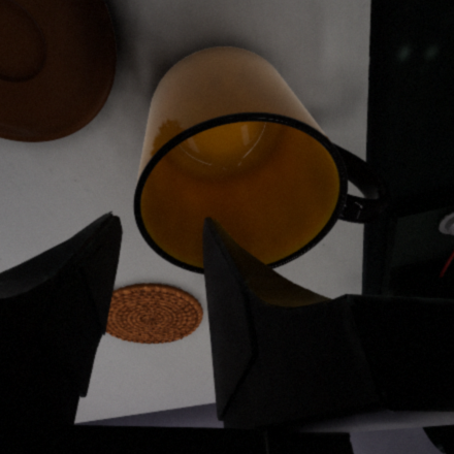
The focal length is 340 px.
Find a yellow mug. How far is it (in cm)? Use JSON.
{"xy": [233, 171], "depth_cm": 22.5}
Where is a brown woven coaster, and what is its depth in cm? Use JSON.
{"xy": [132, 318], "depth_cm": 34.7}
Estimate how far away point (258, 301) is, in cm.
6.7
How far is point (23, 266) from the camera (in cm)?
8.5
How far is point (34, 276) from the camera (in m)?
0.080
